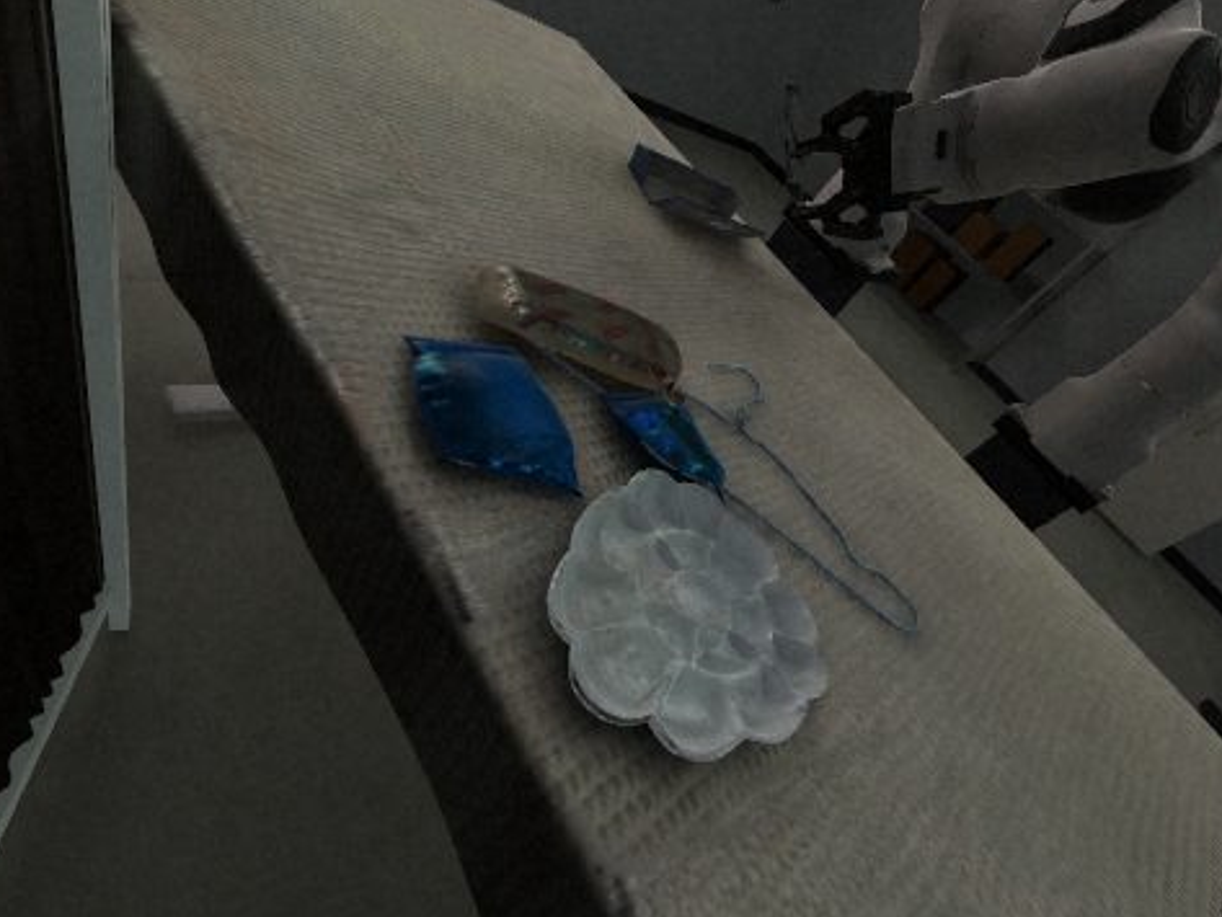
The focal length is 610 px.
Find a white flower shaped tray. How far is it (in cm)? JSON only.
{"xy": [667, 634], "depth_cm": 33.2}
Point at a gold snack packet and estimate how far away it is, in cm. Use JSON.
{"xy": [634, 344], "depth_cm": 44.1}
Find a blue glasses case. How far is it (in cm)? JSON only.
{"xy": [647, 166], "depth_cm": 76.3}
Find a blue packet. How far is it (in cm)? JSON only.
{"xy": [502, 404], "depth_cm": 34.9}
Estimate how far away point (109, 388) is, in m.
0.530
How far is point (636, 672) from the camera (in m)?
0.304
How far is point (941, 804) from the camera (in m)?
0.359
